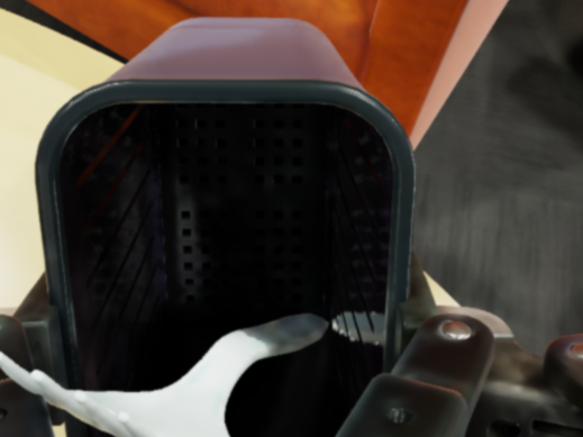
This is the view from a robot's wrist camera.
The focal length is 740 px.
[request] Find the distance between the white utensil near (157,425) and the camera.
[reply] 121 mm.
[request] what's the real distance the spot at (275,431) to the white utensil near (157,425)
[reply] 68 mm.
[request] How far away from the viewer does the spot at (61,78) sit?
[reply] 453 mm.
